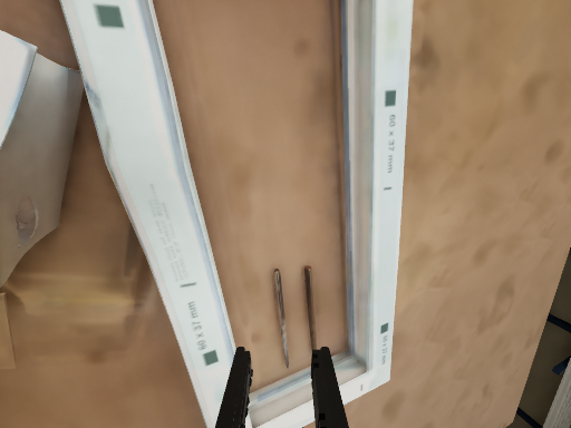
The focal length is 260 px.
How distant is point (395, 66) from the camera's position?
0.218 meters

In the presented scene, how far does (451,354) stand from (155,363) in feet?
1.707

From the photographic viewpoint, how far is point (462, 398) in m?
0.572

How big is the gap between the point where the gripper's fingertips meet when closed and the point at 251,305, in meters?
0.183

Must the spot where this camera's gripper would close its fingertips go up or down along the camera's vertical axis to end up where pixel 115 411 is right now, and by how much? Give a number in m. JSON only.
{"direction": "down", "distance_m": 0.139}

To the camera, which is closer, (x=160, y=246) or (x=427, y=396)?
(x=160, y=246)

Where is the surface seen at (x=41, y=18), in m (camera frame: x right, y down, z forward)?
(-0.154, -0.124, 0.162)

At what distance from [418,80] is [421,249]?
8.63 inches

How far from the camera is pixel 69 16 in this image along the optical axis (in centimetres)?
13.8

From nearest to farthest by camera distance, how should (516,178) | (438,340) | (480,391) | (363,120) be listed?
(363,120) → (516,178) → (438,340) → (480,391)

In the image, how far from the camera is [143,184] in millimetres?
170

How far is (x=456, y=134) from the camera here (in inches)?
12.78

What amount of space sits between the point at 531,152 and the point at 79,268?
0.595 m

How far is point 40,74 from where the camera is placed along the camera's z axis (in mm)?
126

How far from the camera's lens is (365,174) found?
259mm

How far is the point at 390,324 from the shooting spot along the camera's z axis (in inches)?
12.77

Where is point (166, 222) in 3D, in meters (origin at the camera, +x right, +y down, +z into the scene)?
(-0.086, 0.006, 0.185)

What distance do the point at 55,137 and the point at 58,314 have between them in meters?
0.152

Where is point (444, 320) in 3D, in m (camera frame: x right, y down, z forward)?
(0.277, 0.186, 0.446)

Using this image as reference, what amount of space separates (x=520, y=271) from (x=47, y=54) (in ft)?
2.381

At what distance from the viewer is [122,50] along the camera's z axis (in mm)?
149

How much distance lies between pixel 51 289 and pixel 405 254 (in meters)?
0.387

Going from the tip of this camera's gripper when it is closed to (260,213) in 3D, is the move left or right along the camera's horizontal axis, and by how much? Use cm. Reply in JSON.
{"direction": "left", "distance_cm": 2.4}

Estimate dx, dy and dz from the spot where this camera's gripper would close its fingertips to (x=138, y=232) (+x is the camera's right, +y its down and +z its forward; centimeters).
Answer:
(-10.3, -5.1, 7.1)

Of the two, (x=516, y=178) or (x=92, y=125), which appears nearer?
(x=92, y=125)

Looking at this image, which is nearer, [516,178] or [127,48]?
[127,48]

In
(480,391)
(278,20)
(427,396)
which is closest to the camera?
(278,20)
